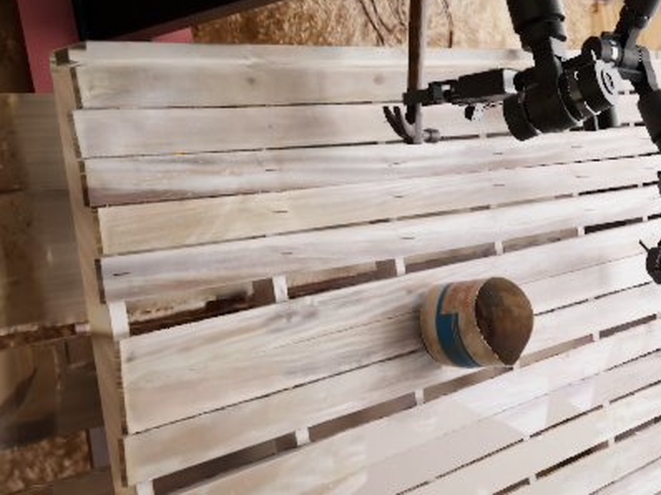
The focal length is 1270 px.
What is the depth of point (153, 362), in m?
1.86
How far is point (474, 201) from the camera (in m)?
2.57
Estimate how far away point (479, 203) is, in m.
2.58
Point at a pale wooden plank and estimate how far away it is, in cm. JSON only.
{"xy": [301, 215], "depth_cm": 215.3}
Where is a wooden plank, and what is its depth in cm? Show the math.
Pixel: (186, 132)
Opposite edges: (236, 108), (237, 150)
Span in pixels = √((237 − 236)² + (150 − 108)²) = 42 px
True span ≈ 7.0 cm
Distance = focal length × true span / span in pixels = 1270 × 7.0 / 42 = 211.7 cm
